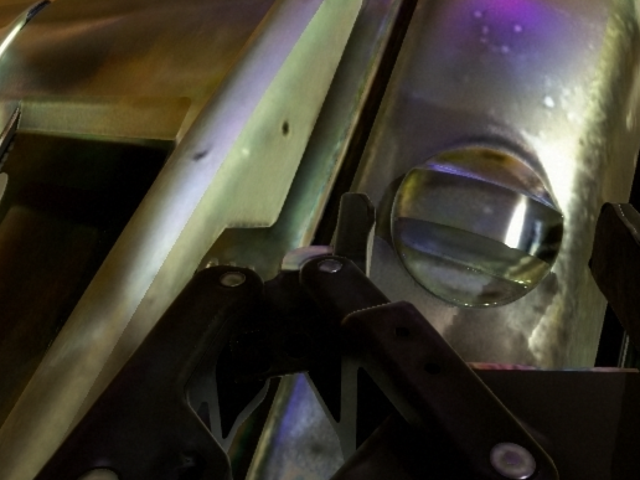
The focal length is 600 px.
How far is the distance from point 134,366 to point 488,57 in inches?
5.93

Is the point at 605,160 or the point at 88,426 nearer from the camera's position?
the point at 88,426

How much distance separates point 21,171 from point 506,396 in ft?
0.980

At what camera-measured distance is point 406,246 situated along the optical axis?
0.172m

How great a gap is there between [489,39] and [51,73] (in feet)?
0.821

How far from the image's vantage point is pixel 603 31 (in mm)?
196

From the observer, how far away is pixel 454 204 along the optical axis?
163 millimetres

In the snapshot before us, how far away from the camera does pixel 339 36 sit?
0.701 feet

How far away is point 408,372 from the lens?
83mm

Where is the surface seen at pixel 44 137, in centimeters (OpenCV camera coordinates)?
(-14.3, -5.4, 32.2)

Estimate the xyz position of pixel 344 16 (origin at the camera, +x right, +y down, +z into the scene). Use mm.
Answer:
(9, -81, 214)

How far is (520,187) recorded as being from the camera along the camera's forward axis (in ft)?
0.575

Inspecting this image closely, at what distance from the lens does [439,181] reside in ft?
0.546

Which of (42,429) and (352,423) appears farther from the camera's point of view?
(42,429)

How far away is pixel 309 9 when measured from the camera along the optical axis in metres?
0.207

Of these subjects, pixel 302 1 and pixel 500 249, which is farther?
pixel 302 1

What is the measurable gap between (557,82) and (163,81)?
0.574 ft
